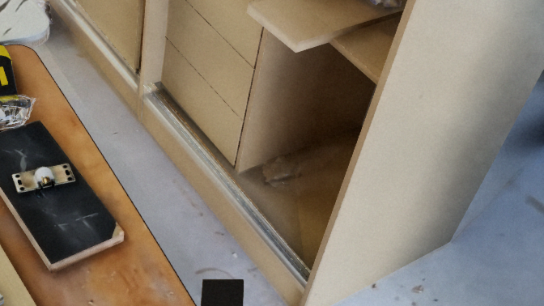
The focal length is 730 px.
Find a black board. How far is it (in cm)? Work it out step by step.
Position in the image: (61, 230)
Edges: (12, 213), (78, 170)
Size in the image = √((78 - 12)² + (213 - 170)²) = 79 px
Real size ≈ 10.6 cm
Depth = focal length · real size / size in the image = 730 · 10.6 / 79 = 97.9 cm
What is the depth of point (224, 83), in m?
1.885
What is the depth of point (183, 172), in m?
2.127
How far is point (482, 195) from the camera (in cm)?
225.3
